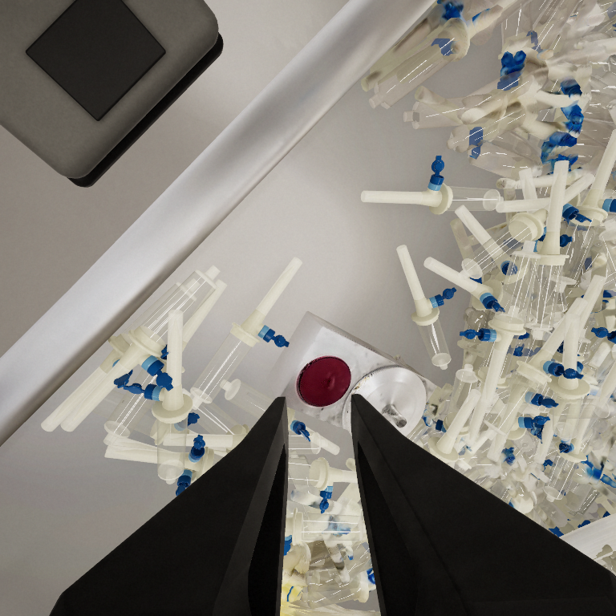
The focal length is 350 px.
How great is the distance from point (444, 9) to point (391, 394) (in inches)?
7.97

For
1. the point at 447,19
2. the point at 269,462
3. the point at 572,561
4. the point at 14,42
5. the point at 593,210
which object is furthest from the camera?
the point at 14,42

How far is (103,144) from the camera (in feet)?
2.382

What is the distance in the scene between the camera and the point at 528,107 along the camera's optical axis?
19.1 cm

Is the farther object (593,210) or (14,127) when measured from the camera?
(14,127)

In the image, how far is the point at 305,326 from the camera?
0.656ft

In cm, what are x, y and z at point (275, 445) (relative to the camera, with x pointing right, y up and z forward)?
(-0.8, -3.3, 8.3)

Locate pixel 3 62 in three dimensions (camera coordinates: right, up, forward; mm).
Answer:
(-558, 449, 633)

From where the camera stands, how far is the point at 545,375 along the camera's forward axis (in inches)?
7.63

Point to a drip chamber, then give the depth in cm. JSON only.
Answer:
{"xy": [429, 319], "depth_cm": 21.9}

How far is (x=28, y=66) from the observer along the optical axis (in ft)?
2.115

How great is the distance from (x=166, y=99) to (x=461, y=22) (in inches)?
32.73

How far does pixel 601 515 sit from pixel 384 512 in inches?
17.68

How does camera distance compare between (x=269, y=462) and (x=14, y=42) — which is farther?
(x=14, y=42)

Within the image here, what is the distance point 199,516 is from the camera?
0.174ft

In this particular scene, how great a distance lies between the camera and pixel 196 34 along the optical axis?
0.713 m

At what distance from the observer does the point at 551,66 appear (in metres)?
0.194
